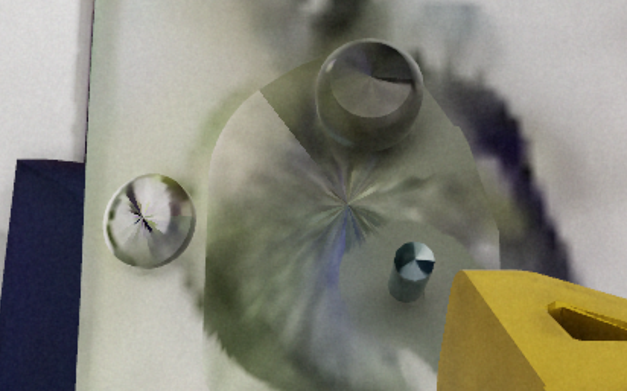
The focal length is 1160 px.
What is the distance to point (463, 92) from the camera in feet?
0.601

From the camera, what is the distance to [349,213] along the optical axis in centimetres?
17.8

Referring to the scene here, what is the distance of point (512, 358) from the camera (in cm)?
7.0

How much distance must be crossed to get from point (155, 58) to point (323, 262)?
4.4 cm

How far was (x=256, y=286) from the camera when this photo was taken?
17.4 centimetres

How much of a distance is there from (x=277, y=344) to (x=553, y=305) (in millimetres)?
99

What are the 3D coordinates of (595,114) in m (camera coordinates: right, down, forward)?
(0.043, -0.012, 0.182)

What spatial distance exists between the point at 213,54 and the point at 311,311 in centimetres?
4.5

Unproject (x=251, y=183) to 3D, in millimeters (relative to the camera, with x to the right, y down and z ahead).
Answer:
(-10, -2, 179)

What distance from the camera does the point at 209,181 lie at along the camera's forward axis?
17.9cm

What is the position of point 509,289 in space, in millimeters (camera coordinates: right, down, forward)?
(13, 6, 78)

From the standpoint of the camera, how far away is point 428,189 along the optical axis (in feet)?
0.586

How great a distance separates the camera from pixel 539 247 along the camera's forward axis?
0.176 m

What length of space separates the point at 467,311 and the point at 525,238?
0.098 meters

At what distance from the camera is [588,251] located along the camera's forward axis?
0.175m

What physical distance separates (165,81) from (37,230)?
0.796 feet

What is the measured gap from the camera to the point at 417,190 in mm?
179
